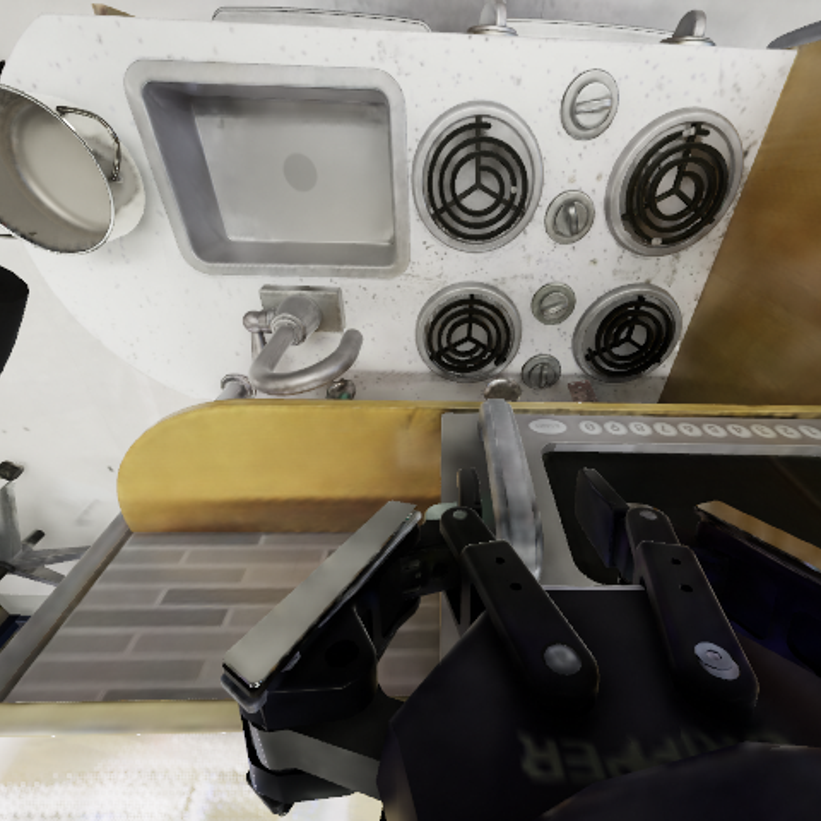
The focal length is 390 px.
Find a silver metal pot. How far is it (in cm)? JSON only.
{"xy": [59, 197], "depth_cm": 40.3}
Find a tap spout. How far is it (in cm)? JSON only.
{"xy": [349, 351], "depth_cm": 33.7}
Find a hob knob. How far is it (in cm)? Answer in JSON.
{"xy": [585, 108], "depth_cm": 35.7}
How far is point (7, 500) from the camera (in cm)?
129.7
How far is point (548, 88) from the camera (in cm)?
36.4
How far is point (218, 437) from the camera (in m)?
0.278
